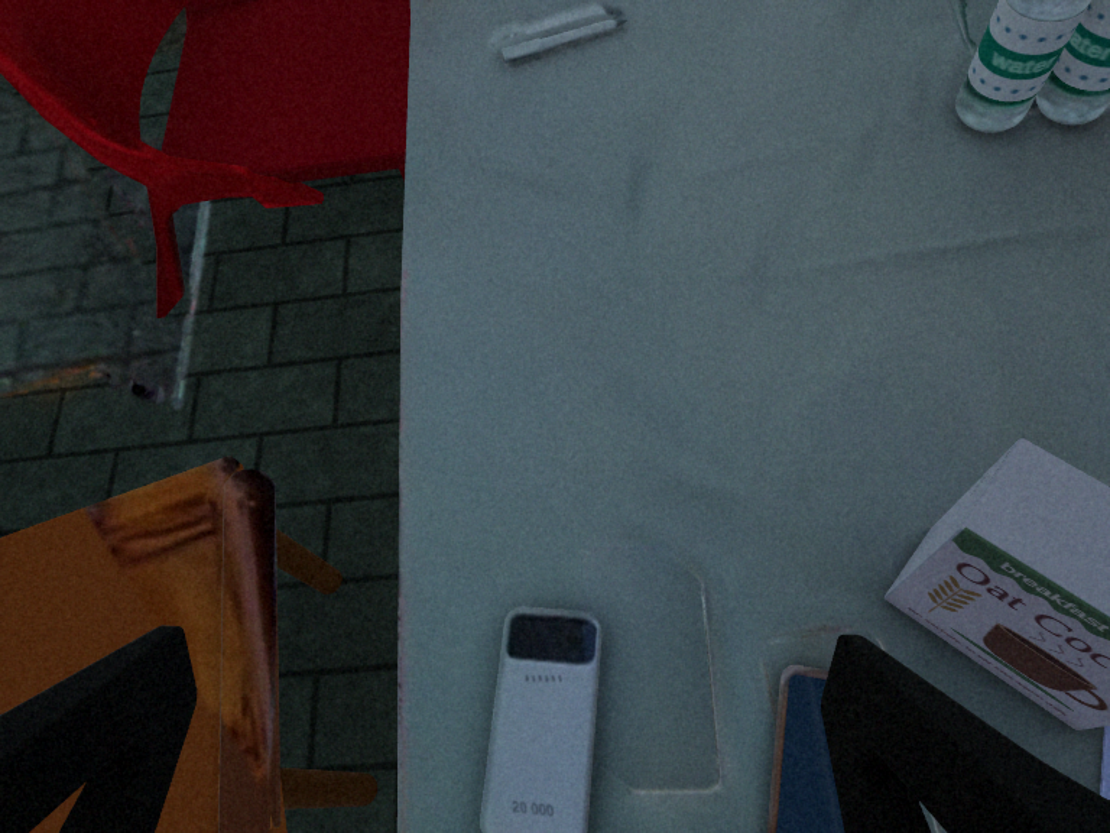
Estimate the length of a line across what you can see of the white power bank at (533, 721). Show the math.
True size ~ 7.1 cm
Edge pixels: (493, 718), (595, 726)
Apparent size = sqrt((595 - 493)**2 + (726 - 718)**2) = 102 px
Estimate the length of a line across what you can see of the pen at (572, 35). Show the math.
True size ~ 13.9 cm
Edge pixels: (503, 56), (627, 20)
Apparent size = sqrt((627 - 503)**2 + (56 - 20)**2) = 129 px
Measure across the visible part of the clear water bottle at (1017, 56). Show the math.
True size ~ 6.4 cm
Edge pixels: (982, 36), (1049, 74)
Apparent size = sqrt((1049 - 982)**2 + (74 - 36)**2) = 77 px
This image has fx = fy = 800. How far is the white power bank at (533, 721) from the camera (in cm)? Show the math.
Distance = focal length * true size / apparent size = 800 * 7.1 / 102 = 55.7 cm
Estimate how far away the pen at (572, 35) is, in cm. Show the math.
Distance = focal length * true size / apparent size = 800 * 13.9 / 129 = 86.2 cm
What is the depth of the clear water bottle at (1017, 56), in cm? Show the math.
Distance = focal length * true size / apparent size = 800 * 6.4 / 77 = 66.5 cm
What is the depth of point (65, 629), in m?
0.829
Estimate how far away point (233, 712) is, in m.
0.755
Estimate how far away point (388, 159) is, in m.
1.131
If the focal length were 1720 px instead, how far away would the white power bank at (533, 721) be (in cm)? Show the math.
Distance = focal length * true size / apparent size = 1720 * 7.1 / 102 = 119.7 cm
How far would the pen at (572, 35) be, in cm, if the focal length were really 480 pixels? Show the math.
Distance = focal length * true size / apparent size = 480 * 13.9 / 129 = 51.7 cm
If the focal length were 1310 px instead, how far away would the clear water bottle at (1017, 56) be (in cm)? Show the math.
Distance = focal length * true size / apparent size = 1310 * 6.4 / 77 = 108.9 cm
